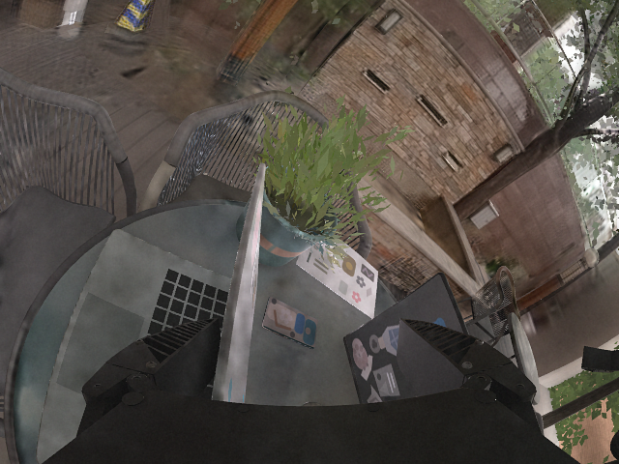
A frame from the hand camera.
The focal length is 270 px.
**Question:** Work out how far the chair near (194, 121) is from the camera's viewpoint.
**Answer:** I'd say 21.3 inches.

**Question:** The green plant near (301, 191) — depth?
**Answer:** Its depth is about 14.3 inches.

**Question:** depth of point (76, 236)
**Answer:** 18.9 inches or so.

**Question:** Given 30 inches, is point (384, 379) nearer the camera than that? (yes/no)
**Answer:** Yes

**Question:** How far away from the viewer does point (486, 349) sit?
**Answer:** I'd estimate 3.2 inches.

